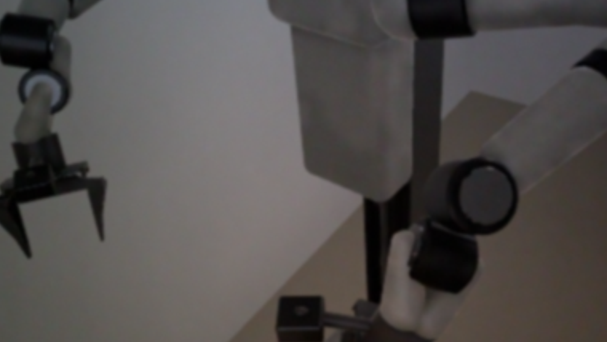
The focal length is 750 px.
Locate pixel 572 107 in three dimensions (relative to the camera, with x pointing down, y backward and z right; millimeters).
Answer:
(-52, -621, 223)

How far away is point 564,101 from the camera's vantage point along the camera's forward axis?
2.049ft

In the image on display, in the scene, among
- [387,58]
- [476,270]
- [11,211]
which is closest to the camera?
[476,270]

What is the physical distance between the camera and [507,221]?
0.604 meters

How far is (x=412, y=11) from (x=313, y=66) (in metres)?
0.309

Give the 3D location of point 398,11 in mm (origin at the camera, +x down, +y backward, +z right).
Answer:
(-170, -813, 102)

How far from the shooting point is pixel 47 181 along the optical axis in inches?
33.28

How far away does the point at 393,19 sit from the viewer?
820 millimetres

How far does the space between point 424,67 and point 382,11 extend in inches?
14.59

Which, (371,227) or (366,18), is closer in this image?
(366,18)

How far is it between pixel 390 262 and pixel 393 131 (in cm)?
48.6

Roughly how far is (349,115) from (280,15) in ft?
0.573

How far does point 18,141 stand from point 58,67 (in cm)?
10.1

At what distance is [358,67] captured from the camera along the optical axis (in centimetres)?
103.9

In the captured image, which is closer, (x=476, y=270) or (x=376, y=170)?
(x=476, y=270)

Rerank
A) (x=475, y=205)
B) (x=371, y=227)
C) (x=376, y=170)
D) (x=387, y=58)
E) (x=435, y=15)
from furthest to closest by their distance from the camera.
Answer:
(x=371, y=227) → (x=376, y=170) → (x=387, y=58) → (x=435, y=15) → (x=475, y=205)

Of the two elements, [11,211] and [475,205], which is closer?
[475,205]

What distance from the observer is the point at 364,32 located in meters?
0.962

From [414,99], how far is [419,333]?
0.613 m

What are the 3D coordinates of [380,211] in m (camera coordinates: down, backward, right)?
(0.074, -1.349, 0.140)

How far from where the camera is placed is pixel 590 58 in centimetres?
64.6

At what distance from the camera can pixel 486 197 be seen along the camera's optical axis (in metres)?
0.597

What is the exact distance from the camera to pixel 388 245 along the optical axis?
1.407 meters
